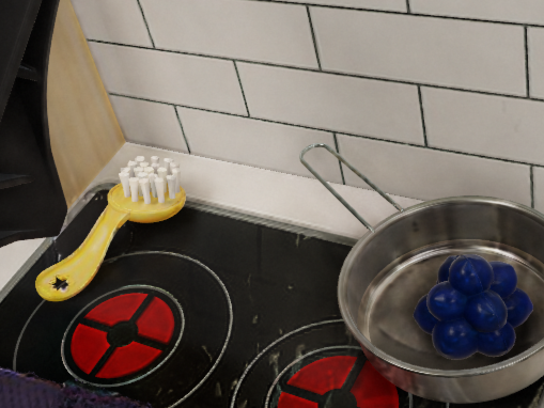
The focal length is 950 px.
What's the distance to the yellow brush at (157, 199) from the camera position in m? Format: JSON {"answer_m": 0.499}
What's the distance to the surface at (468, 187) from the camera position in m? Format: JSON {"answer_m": 0.462}
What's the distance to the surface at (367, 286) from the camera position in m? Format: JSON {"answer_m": 0.435}
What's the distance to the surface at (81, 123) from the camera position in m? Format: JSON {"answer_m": 0.533}
